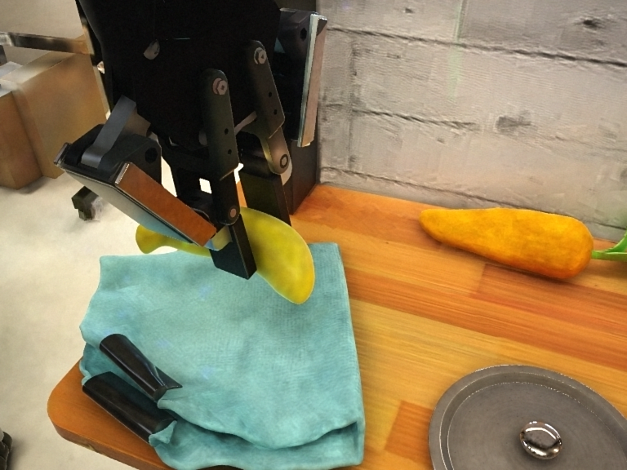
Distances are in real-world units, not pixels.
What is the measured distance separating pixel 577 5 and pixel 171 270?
0.276 m

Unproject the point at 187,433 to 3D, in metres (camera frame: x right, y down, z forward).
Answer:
(-0.059, 0.092, 0.281)

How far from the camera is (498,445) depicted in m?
0.283

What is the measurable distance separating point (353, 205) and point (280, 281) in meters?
0.173

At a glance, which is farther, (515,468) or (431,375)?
(431,375)

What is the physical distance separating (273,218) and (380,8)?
0.163 m

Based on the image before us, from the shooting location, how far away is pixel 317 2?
0.384 metres

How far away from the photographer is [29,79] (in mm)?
1389

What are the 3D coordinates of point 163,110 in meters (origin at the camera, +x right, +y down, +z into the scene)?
(-0.053, -0.044, 0.212)

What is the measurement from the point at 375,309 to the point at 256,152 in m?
0.129

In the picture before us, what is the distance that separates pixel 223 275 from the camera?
37.2cm

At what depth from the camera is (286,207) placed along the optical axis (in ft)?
0.981

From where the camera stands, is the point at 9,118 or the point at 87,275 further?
the point at 9,118

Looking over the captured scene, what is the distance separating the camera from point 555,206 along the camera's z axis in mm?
402

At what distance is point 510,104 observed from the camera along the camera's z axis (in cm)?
37.5

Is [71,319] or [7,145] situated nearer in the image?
[71,319]

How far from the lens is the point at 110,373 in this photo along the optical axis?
12.09 inches
